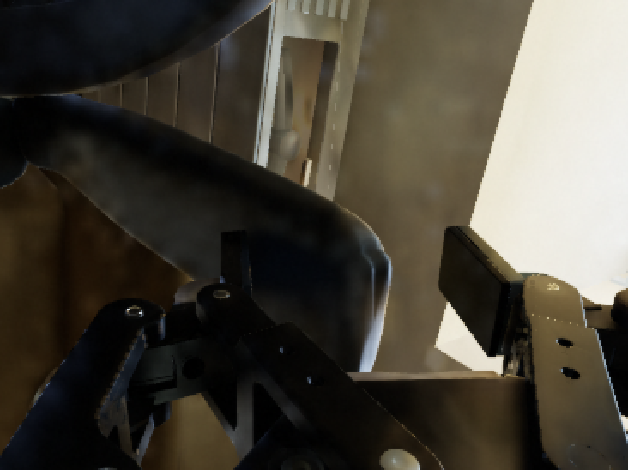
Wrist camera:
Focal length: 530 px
The extra depth of the spot at pixel (489,108) over the spot at pixel (247,184) is 12.6 inches.
In this photo, of the spot at pixel (543,345) and the spot at pixel (577,465), the one closer to the camera is the spot at pixel (577,465).
Of the spot at pixel (398,230) and the spot at pixel (585,333), the one farther from the camera is the spot at pixel (398,230).
The z-distance from the camera to the spot at pixel (146,379) is 4.4 inches.
